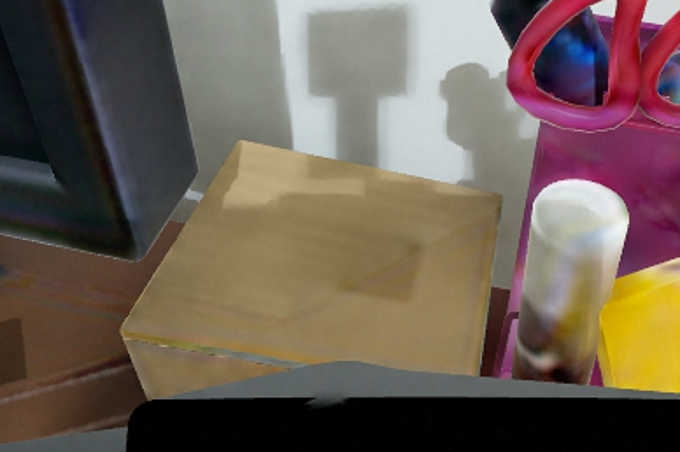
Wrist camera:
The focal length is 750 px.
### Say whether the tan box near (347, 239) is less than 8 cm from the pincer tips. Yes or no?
No.

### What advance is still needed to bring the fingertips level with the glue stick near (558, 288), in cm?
8.3 cm.

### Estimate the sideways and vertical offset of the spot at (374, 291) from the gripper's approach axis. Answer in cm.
Left by 0.6 cm, down by 1.9 cm.

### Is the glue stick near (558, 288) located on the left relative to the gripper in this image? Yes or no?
No.

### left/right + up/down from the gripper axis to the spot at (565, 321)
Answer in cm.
Right by 3.8 cm, down by 1.8 cm.

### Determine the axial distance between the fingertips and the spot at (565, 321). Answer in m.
0.087 m.

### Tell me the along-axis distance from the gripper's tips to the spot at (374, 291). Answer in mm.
112 mm.

